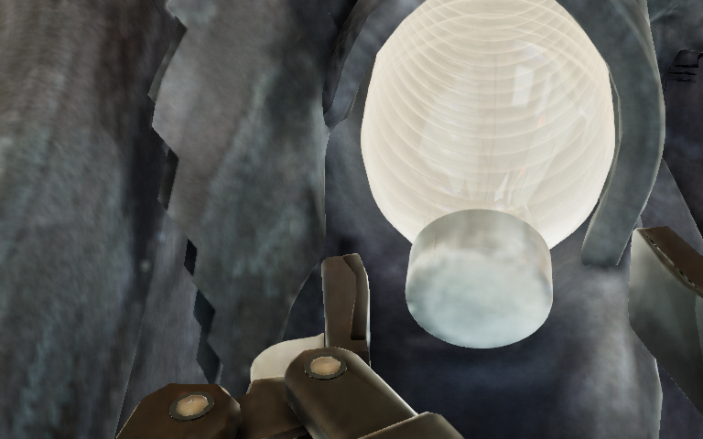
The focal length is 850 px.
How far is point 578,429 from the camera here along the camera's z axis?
6.43 inches

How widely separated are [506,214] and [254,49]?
0.07 m

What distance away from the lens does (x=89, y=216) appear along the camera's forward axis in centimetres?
14.6

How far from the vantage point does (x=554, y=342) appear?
18.3 cm

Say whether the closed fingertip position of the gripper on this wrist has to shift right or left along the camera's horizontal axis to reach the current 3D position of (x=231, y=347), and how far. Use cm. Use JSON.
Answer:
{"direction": "left", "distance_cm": 5.1}

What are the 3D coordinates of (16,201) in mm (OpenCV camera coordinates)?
(-53, -3, 134)

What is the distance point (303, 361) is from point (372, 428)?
0.02m

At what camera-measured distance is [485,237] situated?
16.6cm

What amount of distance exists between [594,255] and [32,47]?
132mm

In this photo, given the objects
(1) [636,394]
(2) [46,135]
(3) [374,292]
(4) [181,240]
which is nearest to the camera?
(2) [46,135]

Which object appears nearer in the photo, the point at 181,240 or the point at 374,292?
the point at 374,292

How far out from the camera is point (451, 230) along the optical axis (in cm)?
17.0

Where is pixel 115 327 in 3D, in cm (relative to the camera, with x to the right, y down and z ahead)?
(-4.0, 1.8, 14.3)

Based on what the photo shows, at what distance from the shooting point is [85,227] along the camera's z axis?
0.14 m

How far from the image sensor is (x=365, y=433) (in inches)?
4.07

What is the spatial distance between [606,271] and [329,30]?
0.288 ft

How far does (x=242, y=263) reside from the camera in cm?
16.3

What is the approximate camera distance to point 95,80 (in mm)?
176

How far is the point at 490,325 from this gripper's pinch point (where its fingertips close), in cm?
1.2

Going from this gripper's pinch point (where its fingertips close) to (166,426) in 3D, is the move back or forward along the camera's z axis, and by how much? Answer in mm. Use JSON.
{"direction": "back", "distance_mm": 60}

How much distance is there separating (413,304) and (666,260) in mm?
51

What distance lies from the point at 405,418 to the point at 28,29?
0.12m

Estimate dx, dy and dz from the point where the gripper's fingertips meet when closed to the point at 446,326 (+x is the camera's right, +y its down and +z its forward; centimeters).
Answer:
(-0.9, 1.1, 0.9)

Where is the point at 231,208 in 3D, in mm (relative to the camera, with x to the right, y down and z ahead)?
(-23, -2, 163)

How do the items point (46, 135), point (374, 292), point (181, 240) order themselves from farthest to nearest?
point (181, 240) → point (374, 292) → point (46, 135)

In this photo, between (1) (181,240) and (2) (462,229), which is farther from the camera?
(1) (181,240)
